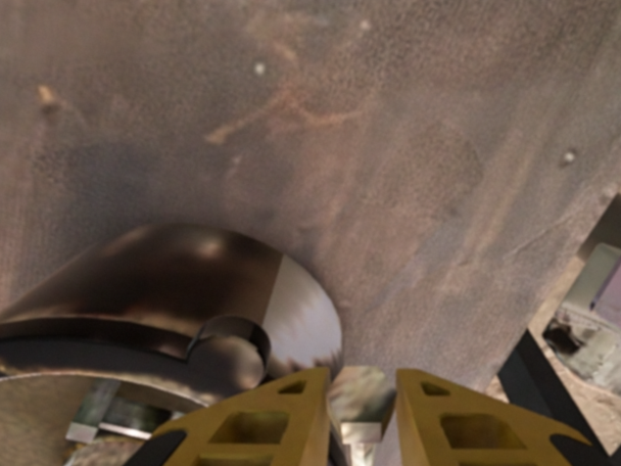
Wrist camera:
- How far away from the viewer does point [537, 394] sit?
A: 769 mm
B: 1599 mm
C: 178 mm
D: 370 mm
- D
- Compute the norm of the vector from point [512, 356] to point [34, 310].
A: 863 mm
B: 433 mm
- B
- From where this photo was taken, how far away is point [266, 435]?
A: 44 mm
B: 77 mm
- B
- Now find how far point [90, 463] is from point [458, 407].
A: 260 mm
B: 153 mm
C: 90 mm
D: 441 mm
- B
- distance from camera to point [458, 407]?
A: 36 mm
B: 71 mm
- B
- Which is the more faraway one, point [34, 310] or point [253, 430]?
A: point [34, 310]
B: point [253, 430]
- A
